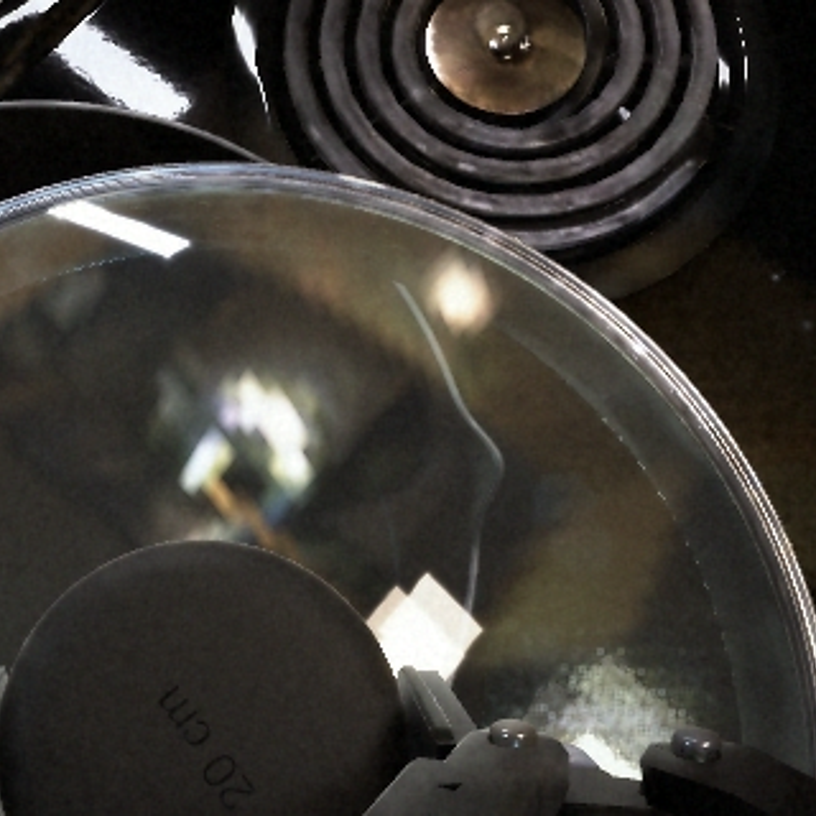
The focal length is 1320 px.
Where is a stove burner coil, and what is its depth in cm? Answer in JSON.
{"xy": [524, 93], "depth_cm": 43.1}
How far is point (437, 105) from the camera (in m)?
0.429
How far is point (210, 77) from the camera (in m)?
0.449
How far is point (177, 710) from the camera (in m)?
0.169
